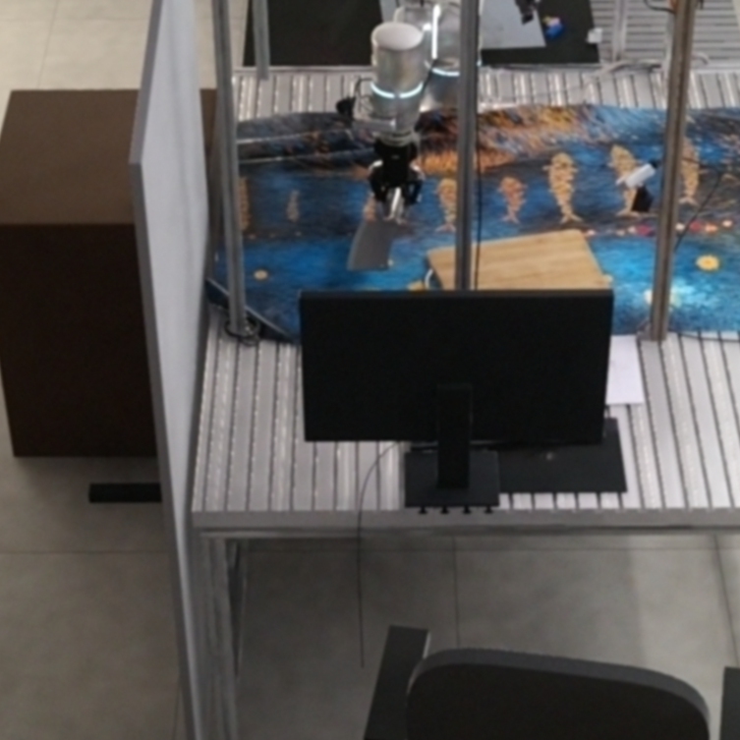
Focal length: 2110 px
[INFO] the spot at (256, 298) z-depth (meters): 4.31
[INFO] distance camera to the knife seen at (370, 243) (meters): 4.36
[INFO] viewer distance to the spot at (187, 35) (meters): 4.11
